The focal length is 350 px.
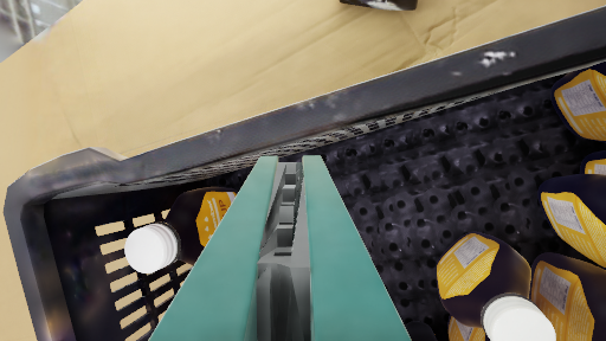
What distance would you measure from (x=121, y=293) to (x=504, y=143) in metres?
0.392

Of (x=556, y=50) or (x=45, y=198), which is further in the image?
(x=45, y=198)

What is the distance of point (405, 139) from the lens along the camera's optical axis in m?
0.388

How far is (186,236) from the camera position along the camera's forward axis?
1.015 feet

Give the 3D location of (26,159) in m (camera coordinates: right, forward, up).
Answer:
(-0.430, 0.542, 0.017)

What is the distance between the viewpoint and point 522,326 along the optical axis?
8.58 inches

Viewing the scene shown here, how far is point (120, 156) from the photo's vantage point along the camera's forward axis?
212mm

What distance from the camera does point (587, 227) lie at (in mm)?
276

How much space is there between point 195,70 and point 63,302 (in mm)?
328

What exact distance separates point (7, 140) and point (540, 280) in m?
0.744

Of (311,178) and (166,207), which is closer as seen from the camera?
(311,178)

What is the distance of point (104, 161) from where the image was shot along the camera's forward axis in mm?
204

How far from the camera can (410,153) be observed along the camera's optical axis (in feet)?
1.271

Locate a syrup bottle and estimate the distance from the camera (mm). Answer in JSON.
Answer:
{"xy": [474, 255], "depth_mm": 311}

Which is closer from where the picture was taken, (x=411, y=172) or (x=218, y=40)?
(x=411, y=172)

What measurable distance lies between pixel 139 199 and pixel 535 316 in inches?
12.92

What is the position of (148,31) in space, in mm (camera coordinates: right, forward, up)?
(-215, 485, 193)

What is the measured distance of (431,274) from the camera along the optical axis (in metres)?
0.390
